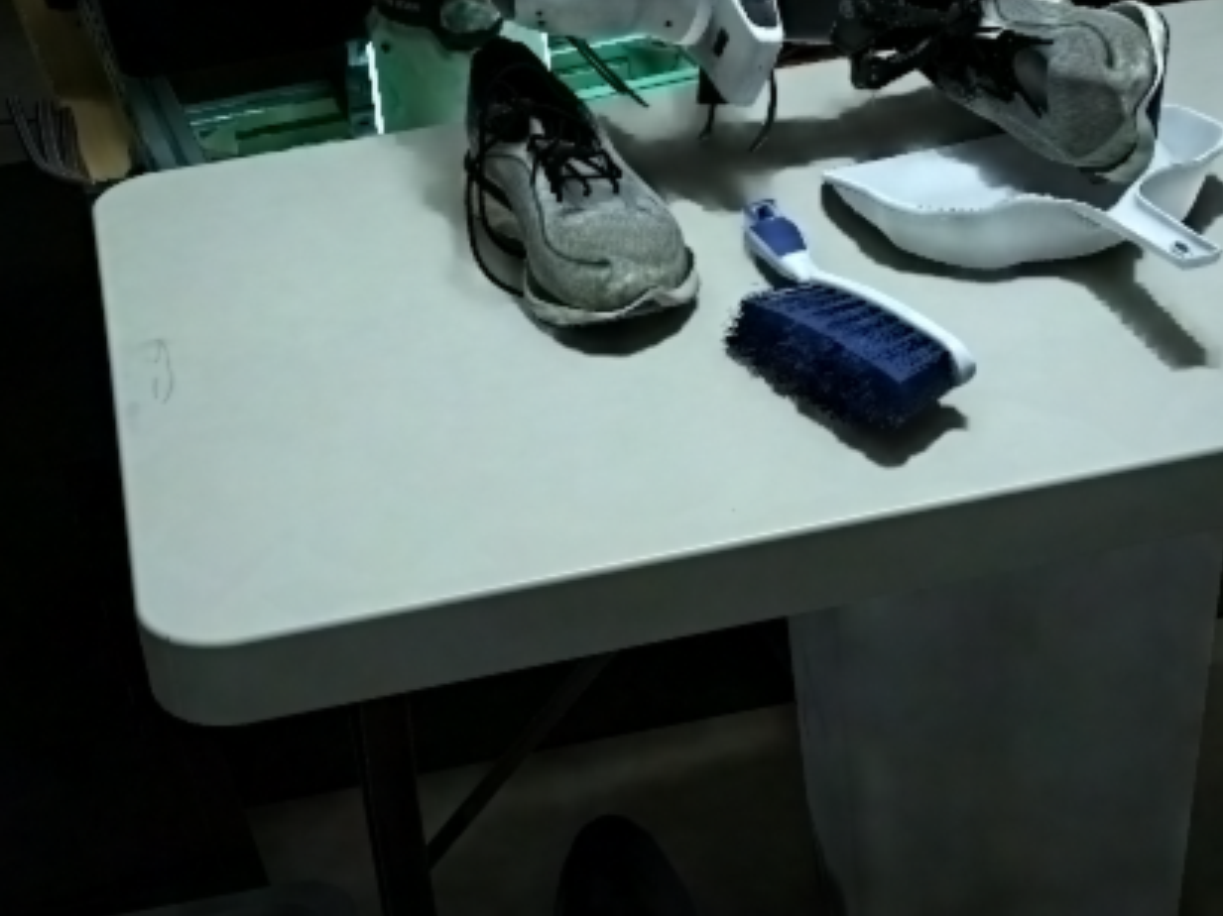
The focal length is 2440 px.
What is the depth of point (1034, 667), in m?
2.015
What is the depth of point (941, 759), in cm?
203.8
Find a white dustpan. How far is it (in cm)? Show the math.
Position in the image: (992, 209)
Edge pixels: (827, 182), (1199, 187)
Span in the image = sqrt((1199 - 827)^2 + (187 - 182)^2) = 372 px
Actual span ≈ 23.4 cm
Distance = focal length * actual span / span in the image = 2440 * 23.4 / 372 = 153.5 cm
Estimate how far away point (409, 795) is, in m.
1.611
